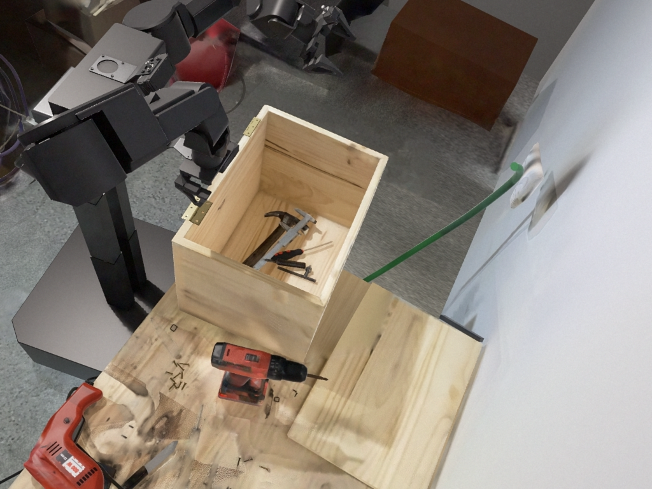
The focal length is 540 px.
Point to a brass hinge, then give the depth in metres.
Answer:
(193, 216), 1.126 metres

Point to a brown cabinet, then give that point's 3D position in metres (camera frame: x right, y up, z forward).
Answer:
[454,41], at (0.564, 0.891, 2.356)

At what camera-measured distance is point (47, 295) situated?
6.304 ft

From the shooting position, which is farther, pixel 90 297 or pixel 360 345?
pixel 90 297

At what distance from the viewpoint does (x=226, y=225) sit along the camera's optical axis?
1.398 meters

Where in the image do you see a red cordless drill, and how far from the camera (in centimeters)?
(248, 379), 116.2 centimeters

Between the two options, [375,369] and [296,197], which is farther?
[296,197]

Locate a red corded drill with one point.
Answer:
(56, 442)

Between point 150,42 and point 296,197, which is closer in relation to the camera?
point 150,42

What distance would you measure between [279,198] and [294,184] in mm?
92

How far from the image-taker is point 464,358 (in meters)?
1.420

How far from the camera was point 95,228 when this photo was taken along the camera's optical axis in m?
1.498

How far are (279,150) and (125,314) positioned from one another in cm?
93.4

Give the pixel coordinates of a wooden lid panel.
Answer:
(388, 375)

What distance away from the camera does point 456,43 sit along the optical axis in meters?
2.352

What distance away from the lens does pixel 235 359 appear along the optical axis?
42.84 inches

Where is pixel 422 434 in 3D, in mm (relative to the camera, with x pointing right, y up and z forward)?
(233, -459, 1294)

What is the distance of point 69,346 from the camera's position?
6.045 feet

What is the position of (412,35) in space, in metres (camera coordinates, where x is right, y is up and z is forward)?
(0.378, 0.912, 2.346)

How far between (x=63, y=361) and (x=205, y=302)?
89.6 centimetres

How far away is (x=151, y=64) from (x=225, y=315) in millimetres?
580

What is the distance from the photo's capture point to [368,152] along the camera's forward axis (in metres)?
1.324
